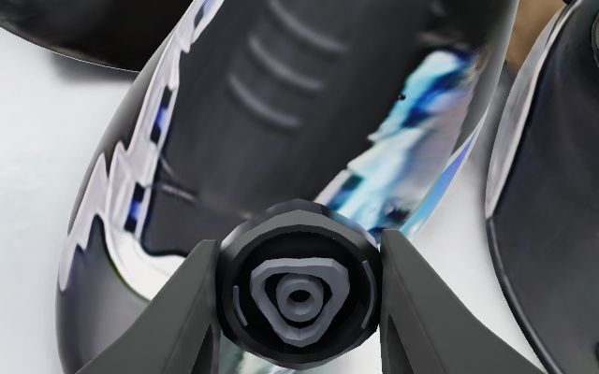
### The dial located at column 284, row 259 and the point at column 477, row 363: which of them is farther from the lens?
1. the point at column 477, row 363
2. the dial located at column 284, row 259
2

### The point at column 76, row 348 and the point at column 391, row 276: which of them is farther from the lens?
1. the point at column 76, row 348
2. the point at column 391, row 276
1

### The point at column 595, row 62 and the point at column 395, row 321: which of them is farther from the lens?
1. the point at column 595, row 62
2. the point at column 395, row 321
1

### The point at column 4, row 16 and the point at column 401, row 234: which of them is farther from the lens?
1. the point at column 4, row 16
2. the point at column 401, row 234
1

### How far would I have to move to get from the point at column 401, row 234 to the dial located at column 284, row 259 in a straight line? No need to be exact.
2 cm

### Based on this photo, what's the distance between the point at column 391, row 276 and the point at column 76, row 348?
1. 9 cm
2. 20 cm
2

